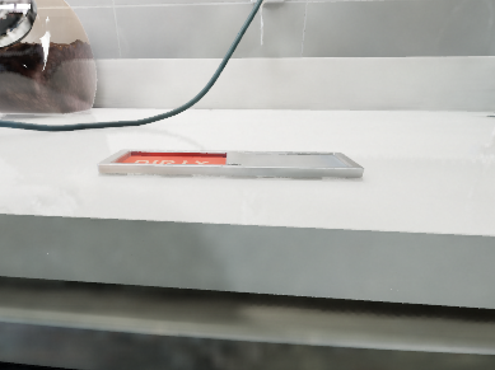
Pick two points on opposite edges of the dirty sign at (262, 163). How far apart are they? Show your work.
Real span ≈ 17.5 cm
Endpoints: (101, 161), (358, 165)
Span in pixels = √((358 − 101)² + (165 − 161)²) = 257 px
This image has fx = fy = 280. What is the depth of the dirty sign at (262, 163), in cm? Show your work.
Distance from the camera = focal length × real span / span in pixels = 280 × 17.5 / 257 = 19.1 cm
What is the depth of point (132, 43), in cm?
63.4
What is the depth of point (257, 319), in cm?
14.4
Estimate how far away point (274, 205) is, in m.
0.147
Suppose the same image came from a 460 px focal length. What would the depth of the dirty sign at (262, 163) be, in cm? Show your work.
Distance from the camera = focal length × real span / span in pixels = 460 × 17.5 / 257 = 31.3 cm
